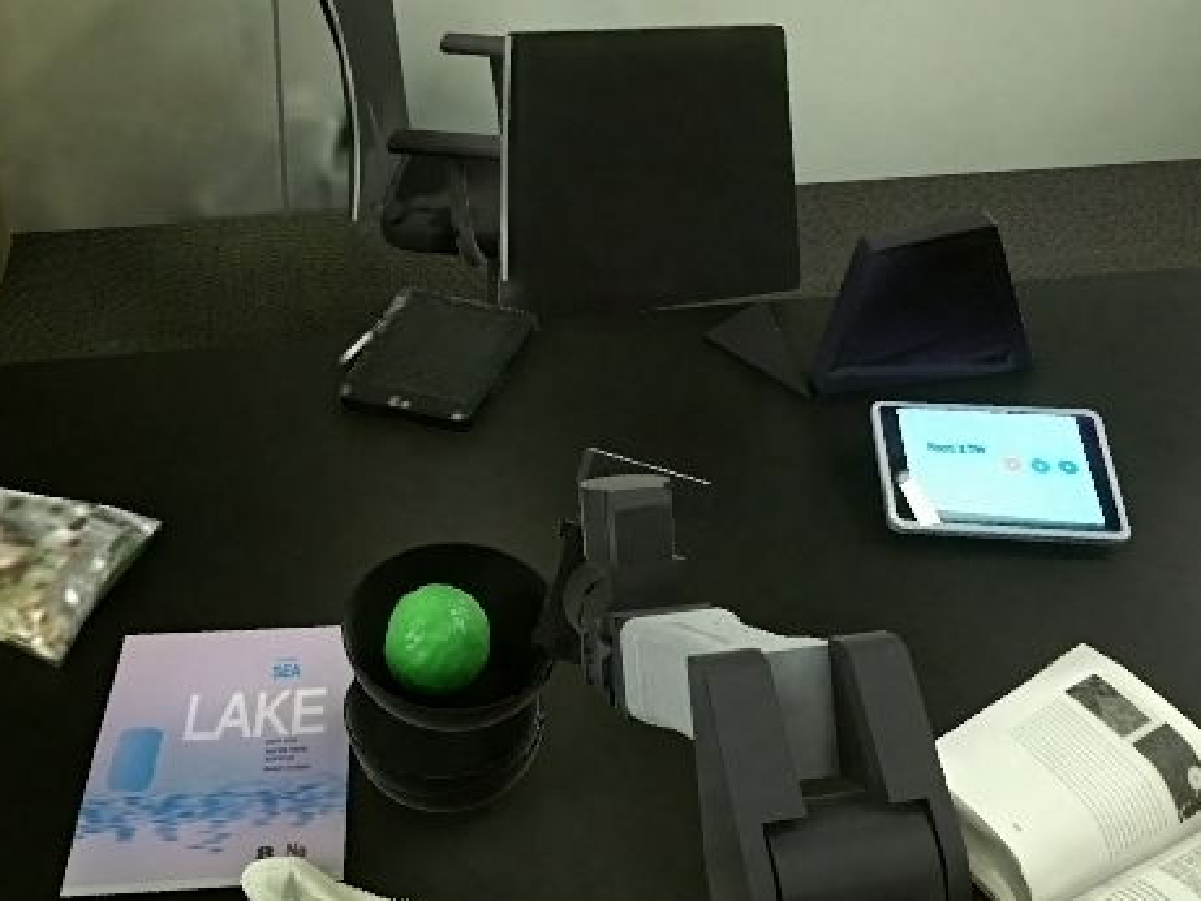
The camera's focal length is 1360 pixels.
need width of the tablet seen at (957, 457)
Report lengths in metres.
0.27
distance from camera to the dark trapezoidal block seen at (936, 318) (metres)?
1.72
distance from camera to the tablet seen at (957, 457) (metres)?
1.54
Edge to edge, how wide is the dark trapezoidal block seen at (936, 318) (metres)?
0.24
